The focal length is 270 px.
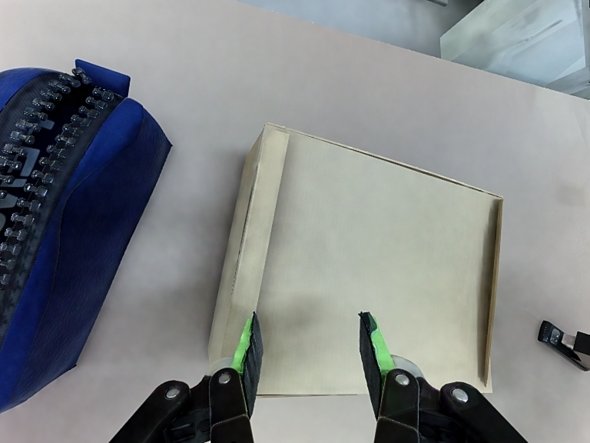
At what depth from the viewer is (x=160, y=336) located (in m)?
0.23

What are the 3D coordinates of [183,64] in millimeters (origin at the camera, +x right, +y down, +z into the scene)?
(-105, -148, 254)

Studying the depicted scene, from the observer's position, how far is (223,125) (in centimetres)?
26.4

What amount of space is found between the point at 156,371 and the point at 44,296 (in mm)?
134

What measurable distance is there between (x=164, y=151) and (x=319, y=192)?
138 millimetres

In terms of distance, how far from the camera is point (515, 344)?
384 mm

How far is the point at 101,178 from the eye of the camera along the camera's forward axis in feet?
0.52

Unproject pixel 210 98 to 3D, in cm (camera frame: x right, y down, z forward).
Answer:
(-8.2, -12.0, 26.1)

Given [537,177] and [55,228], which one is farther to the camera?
[537,177]

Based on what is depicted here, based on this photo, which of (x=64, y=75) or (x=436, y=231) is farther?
(x=436, y=231)

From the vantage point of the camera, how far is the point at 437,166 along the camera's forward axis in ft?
1.16

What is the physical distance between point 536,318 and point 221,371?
49.6 cm

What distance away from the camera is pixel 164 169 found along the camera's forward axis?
24.4 cm

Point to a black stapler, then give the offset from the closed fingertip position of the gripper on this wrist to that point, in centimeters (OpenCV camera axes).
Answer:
(550,334), offset (36.6, 10.4, 24.0)

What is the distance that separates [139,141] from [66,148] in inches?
1.48

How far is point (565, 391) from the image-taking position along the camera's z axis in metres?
0.41

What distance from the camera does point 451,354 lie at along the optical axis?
23.0 cm

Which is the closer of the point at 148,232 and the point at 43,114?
the point at 43,114
